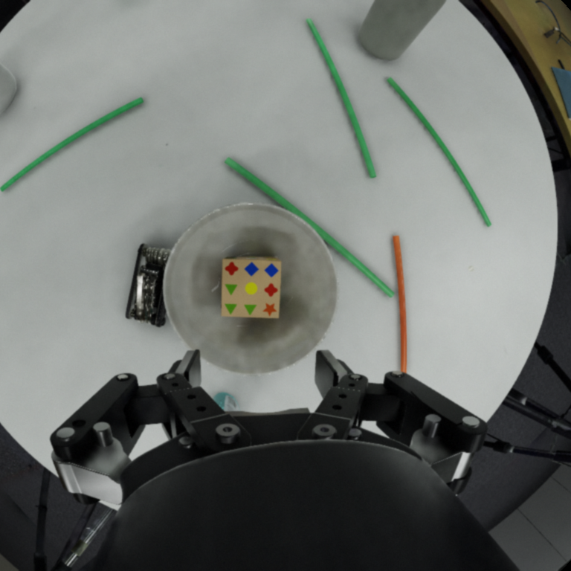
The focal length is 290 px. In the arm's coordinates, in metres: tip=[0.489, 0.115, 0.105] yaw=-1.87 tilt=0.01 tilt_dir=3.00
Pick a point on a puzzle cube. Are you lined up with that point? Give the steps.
Puzzle cube: pixel (244, 279)
Spot straight below the gripper: (254, 311)
Gap right in the image ~ -0.009 m
Gap up in the image ~ 0.040 m
Image right, in the arm's axes = (cos(yaw), sin(yaw)) = (cos(-1.87), sin(-1.87)) = (-0.295, -0.956)
Image up, in the arm's axes = (-sin(yaw), cos(yaw)) = (0.956, -0.295)
Move = gap right * image right + gap up * image up = -0.009 * (-0.295, -0.956) + 0.040 * (0.956, -0.295) = (0.041, -0.003) m
Target = tip + move = (0.489, 0.115) + (0.041, -0.003) = (0.530, 0.112) m
Length of the move = sqrt(0.041**2 + (-0.003)**2) = 0.041 m
Lined up (within 0.02 m)? 0.041 >= 0.02, so no
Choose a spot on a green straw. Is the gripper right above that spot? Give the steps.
Green straw: pixel (254, 180)
Spot straight below the gripper: (254, 311)
Gap right in the image ~ 0.000 m
Gap up in the image ~ 0.145 m
Image right, in the arm's axes = (cos(yaw), sin(yaw)) = (cos(-1.87), sin(-1.87)) = (-0.295, -0.956)
Image up, in the arm's axes = (-sin(yaw), cos(yaw)) = (0.956, -0.295)
Move = gap right * image right + gap up * image up = 0.000 * (-0.295, -0.956) + 0.145 * (0.956, -0.295) = (0.139, -0.043) m
Target = tip + move = (0.489, 0.115) + (0.139, -0.043) = (0.628, 0.072) m
Length of the move = sqrt(0.139**2 + (-0.043)**2) = 0.145 m
Lined up (within 0.02 m)? 0.145 >= 0.02, so no
